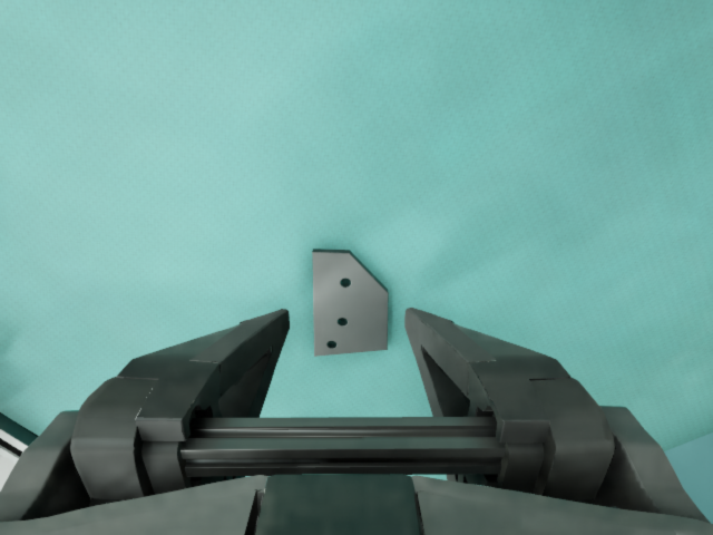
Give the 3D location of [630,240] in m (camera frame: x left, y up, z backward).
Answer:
(-0.128, 0.013, -0.182)

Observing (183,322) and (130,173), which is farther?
(183,322)

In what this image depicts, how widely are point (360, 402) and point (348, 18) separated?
0.19 m

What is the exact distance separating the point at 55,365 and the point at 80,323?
3.1 cm

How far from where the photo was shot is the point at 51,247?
0.604ft

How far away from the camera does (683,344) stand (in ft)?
0.68

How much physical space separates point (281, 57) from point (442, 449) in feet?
0.47

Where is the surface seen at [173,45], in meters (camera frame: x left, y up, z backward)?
(0.069, 0.084, -0.147)

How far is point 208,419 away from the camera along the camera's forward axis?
0.10 m

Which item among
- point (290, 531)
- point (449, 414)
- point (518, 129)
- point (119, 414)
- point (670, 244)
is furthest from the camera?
point (670, 244)

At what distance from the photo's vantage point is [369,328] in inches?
7.85

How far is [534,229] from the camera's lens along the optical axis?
0.18 m

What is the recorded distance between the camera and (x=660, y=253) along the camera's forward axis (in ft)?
0.60

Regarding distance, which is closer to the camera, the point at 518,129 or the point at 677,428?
the point at 518,129

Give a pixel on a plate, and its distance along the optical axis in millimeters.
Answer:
[365, 293], 190 millimeters

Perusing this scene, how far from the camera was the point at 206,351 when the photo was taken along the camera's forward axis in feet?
0.38

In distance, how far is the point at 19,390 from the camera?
214 millimetres

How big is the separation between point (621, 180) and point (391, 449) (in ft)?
0.51
